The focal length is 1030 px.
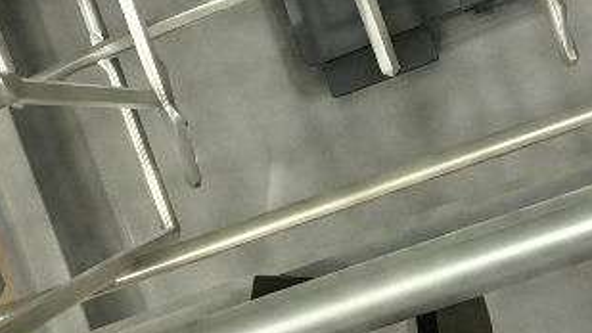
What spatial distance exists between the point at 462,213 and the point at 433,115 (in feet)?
1.683

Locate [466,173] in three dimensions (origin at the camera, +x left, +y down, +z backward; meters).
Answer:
(-0.103, 0.004, -0.620)

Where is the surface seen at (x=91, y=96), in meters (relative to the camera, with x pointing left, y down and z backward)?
(0.034, -0.011, -0.173)

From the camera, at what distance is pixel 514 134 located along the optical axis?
0.601 ft

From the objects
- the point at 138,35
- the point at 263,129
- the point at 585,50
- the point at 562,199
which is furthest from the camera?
the point at 263,129

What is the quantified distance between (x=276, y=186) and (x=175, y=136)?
0.421 metres

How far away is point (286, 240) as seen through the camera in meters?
0.644

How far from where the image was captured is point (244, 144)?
649 millimetres

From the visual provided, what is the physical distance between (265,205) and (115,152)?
0.104m

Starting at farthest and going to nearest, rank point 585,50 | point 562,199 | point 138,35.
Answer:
point 585,50
point 138,35
point 562,199

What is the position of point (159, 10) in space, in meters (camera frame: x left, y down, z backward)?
(0.085, -0.097, -0.660)

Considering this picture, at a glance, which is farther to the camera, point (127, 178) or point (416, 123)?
point (127, 178)

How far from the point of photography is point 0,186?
644 mm

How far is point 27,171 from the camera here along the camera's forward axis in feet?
2.102

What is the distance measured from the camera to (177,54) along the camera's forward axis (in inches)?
25.90

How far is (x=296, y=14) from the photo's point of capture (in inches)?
24.79

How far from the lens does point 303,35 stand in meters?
0.629

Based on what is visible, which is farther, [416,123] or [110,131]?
[110,131]

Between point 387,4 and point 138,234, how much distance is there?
0.214m

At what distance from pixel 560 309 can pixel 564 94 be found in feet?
0.420

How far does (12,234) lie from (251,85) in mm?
174

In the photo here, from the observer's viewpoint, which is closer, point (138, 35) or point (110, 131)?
point (138, 35)

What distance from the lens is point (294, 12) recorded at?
63.0 cm
